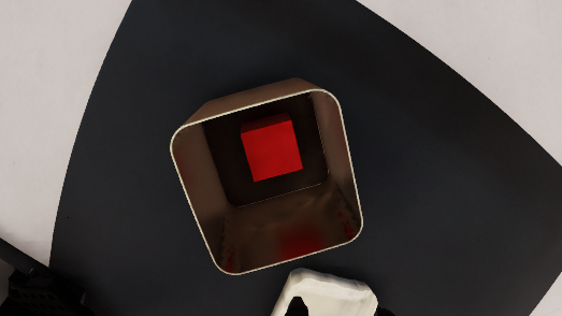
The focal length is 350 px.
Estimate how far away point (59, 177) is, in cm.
19.9
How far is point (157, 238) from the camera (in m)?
0.228
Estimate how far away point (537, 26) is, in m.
0.237
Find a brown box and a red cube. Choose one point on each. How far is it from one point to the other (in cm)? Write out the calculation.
Brown box: at (326, 217), depth ≈ 19.3 cm
Red cube: at (272, 160), depth ≈ 19.5 cm
Offset across the image ≈ 4.4 cm
Depth offset = 19.5 - 19.3 = 0.2 cm
Total distance = √(offset across the image² + depth offset²) = √(4.4² + 0.2²) = 4.4 cm
